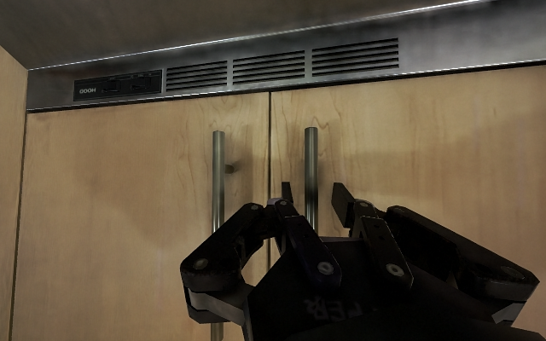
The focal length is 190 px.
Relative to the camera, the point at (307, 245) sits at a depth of 7.9 centimeters.
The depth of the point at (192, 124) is 22.8 centimeters.
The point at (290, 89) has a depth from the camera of 21.1 centimeters.
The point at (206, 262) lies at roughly 7.5 centimeters from the camera.
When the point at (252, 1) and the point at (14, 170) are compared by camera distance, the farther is the point at (14, 170).
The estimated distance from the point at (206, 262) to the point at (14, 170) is 42.5 centimeters.
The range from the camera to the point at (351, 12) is 18.5 centimeters.
